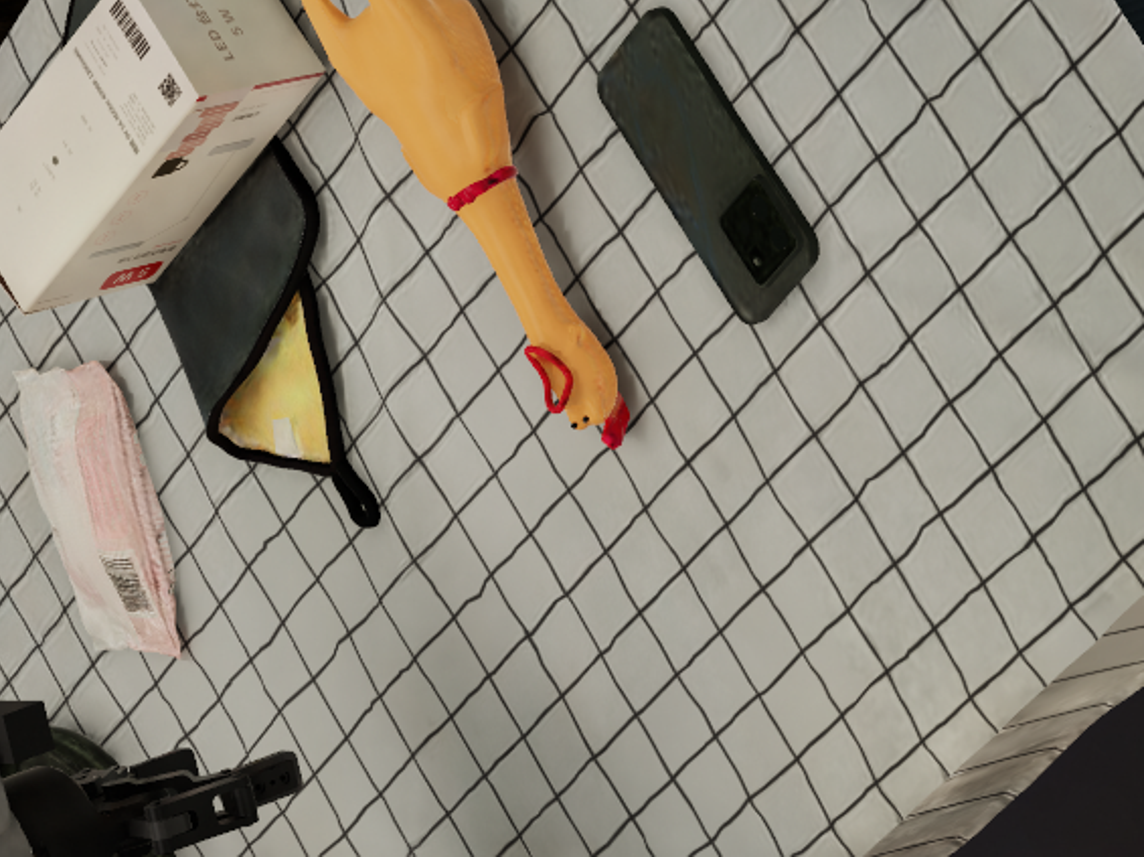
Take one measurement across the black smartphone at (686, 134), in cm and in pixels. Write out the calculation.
True size ≈ 15.6 cm
Edges: (625, 38), (789, 295)
Size in pixels = √((789 − 625)² + (295 − 38)²) = 305 px
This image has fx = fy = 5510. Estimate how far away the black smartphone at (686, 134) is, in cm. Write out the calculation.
Distance = focal length × true size ÷ size in pixels = 5510 × 15.6 ÷ 305 = 281.8 cm
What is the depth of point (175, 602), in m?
3.181
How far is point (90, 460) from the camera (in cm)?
318.2
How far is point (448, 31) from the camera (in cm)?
278.9
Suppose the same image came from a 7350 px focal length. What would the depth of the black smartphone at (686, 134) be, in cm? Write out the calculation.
Distance = focal length × true size ÷ size in pixels = 7350 × 15.6 ÷ 305 = 375.9 cm
